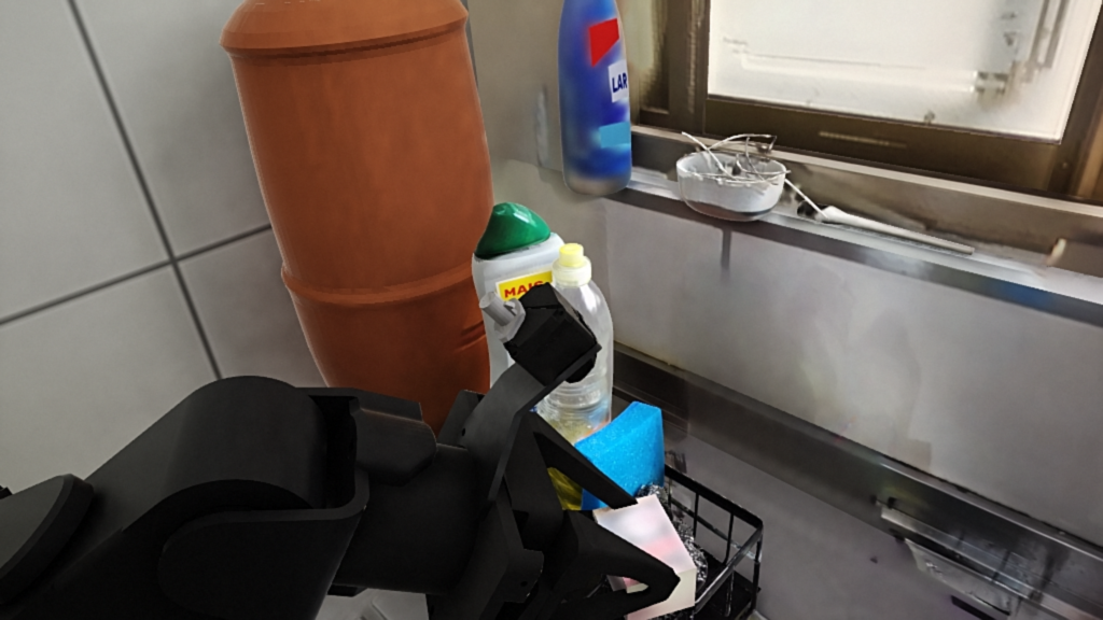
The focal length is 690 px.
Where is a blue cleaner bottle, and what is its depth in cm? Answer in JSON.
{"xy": [603, 95], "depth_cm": 60.3}
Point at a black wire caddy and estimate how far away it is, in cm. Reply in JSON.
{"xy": [724, 593], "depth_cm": 53.9}
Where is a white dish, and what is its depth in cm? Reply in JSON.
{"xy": [758, 182], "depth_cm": 54.6}
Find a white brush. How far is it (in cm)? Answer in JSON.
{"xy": [805, 206], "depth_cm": 56.8}
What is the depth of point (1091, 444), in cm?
46.4
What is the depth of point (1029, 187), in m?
0.49
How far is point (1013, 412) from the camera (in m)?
0.49
